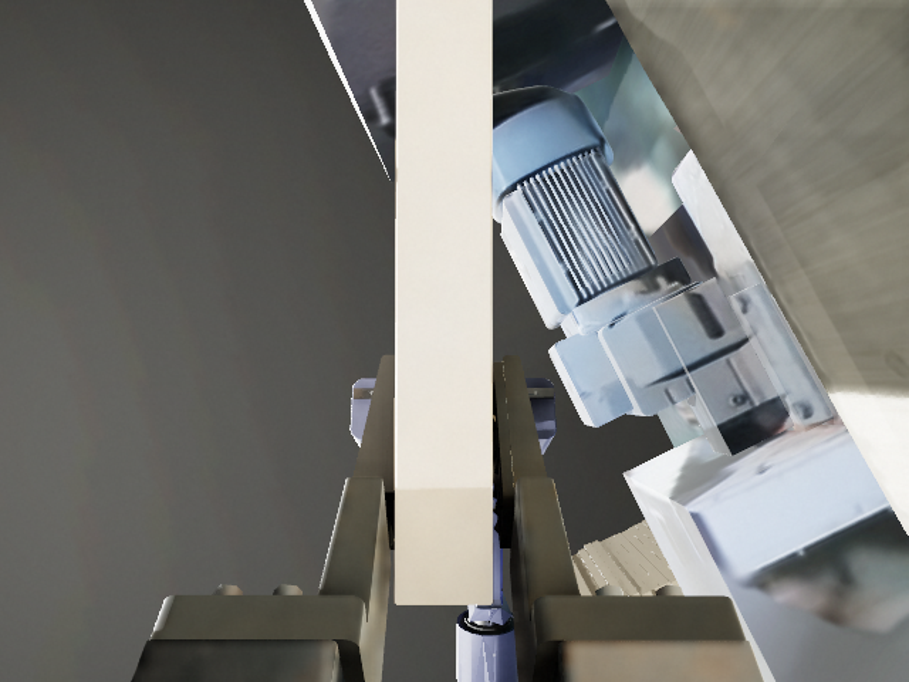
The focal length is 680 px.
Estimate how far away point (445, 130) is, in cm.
11.3
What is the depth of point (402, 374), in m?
0.111
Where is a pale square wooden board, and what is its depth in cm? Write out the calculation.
Location: (458, 235)
Edges: (394, 302), (492, 302)
Size in pixels = 492 - 394 = 98 px
Actual size ~ 1.6 cm
Depth = focal length * actual size / size in pixels = 680 * 1.6 / 98 = 11.1 cm
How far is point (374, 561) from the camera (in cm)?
10.0
